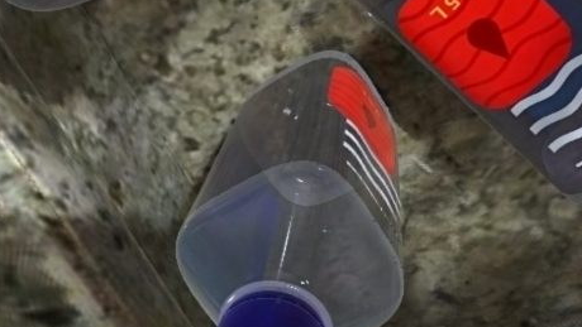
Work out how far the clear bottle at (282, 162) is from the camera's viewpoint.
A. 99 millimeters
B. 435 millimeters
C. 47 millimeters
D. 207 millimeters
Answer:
D.
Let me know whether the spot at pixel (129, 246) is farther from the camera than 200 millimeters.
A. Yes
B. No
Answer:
A.
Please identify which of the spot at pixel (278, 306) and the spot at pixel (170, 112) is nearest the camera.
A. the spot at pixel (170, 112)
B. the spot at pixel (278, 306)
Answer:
B.
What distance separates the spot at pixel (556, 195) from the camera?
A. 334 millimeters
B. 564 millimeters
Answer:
A.
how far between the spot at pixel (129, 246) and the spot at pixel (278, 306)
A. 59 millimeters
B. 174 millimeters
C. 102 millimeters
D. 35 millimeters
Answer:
C.
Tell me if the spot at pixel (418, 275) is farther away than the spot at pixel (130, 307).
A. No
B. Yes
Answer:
B.
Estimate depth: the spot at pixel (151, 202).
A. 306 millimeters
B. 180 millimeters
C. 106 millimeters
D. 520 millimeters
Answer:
A.
